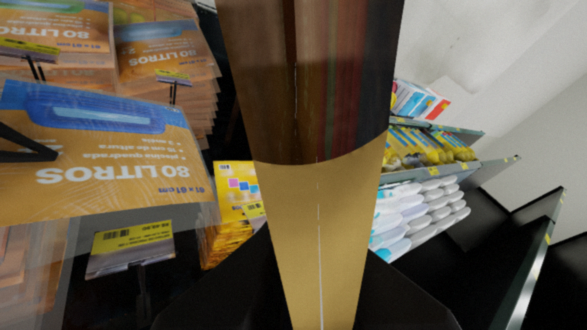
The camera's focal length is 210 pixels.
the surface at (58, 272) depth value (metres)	0.406
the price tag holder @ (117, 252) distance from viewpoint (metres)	0.233
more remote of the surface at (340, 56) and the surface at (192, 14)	surface at (192, 14)
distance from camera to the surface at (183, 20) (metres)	0.730
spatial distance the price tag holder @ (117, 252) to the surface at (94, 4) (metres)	0.755
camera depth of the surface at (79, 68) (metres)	0.511
